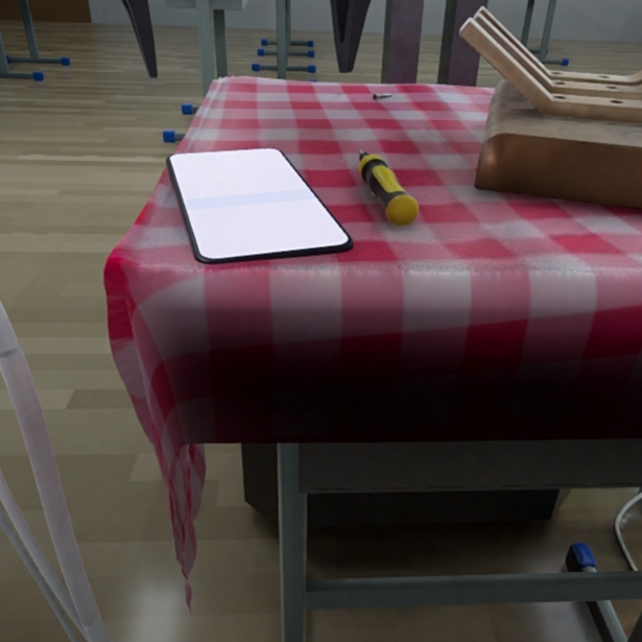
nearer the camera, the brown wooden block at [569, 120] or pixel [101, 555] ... the brown wooden block at [569, 120]
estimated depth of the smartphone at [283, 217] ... 328 millimeters
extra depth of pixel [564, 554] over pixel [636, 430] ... 744 millimeters
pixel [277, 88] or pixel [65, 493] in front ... pixel [277, 88]
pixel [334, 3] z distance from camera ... 339 millimeters
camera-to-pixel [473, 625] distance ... 970 millimeters
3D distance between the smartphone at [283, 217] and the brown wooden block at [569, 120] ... 214 millimeters
